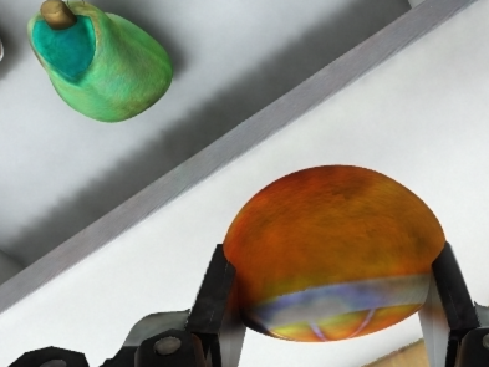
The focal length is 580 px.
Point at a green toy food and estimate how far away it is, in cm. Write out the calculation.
Position in the image: (88, 80)
Endpoints: (63, 99), (126, 20)
Size in pixels = sqrt((126 - 63)^2 + (99 - 20)^2) = 101 px
Actual size: about 6.0 cm
Depth = focal length * actual size / size in pixels = 580 * 6.0 / 101 = 34.5 cm
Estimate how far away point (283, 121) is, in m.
0.26
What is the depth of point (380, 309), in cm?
12.9
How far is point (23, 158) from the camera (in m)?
0.42
